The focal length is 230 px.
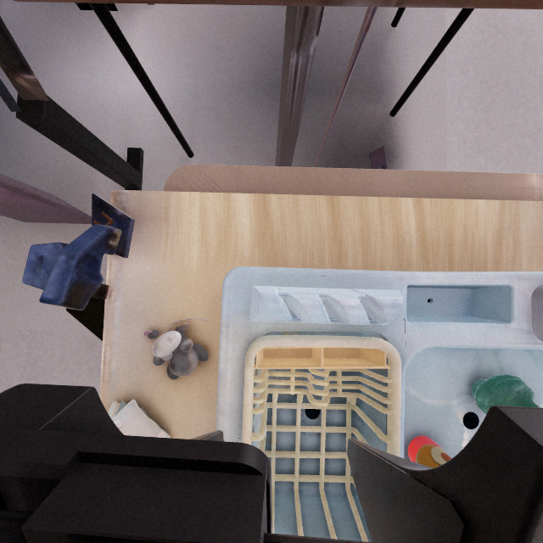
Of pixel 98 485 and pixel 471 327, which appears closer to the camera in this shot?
pixel 98 485

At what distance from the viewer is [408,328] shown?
0.20 meters

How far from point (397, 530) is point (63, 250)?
295 millimetres

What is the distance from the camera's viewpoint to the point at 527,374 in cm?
25.4

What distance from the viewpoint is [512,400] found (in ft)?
0.71

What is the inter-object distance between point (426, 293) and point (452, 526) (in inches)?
8.96

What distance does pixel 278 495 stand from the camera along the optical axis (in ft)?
0.79

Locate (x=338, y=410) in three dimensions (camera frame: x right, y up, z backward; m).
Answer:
(0.073, -0.152, -0.251)

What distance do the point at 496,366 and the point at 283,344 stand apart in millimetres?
253

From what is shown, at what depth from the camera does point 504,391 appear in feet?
0.72

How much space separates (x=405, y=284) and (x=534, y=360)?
20.0cm

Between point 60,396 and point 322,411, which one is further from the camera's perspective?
point 322,411

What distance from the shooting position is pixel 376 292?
196 millimetres

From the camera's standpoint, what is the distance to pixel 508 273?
0.21 meters

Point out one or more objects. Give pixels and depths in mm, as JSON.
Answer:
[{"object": "yellow dish rack", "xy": [355, 349], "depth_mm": 235}, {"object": "blue clamp", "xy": [57, 263], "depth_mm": 214}]

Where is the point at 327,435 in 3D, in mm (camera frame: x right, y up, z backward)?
(61, -179, -249)

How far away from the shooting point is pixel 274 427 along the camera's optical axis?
24.0 cm

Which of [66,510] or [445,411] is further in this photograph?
[445,411]
